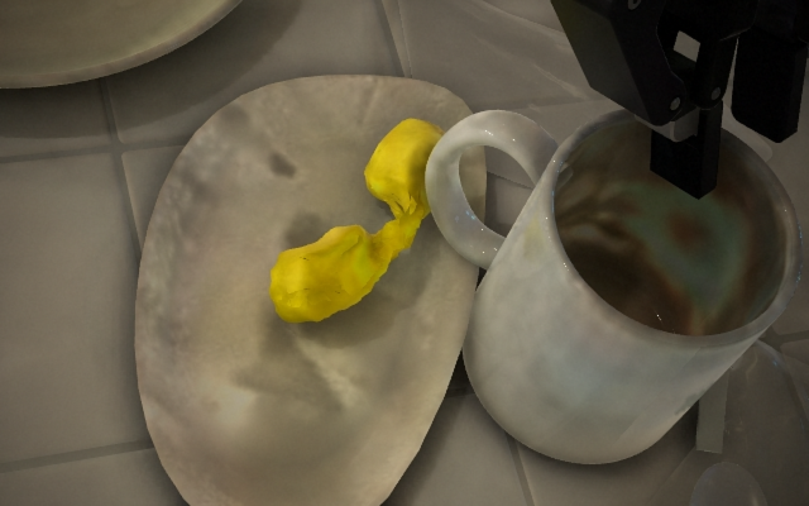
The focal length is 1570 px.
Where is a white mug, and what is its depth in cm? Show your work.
Position in the image: (652, 271)
Edges: (473, 303), (801, 229)
Size in pixels = sqrt((801 - 473)^2 + (303 - 229)^2) = 336 px
Real size: about 11.0 cm
Depth = focal length * real size / size in pixels = 1570 * 11.0 / 336 = 51.4 cm
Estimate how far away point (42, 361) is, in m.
0.514
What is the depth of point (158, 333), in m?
0.517
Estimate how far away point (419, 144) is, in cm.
54.2
